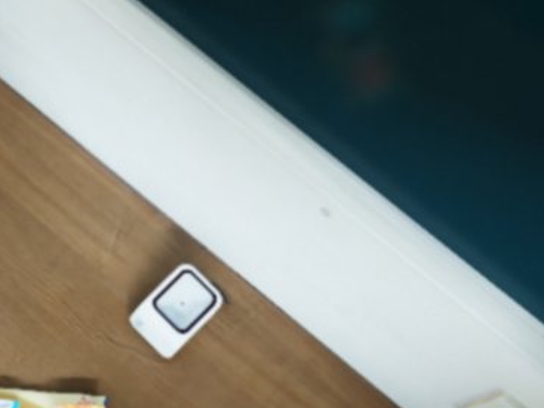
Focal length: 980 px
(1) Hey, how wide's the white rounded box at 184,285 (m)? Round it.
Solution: 0.1
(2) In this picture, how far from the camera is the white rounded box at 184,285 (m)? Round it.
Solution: 1.5
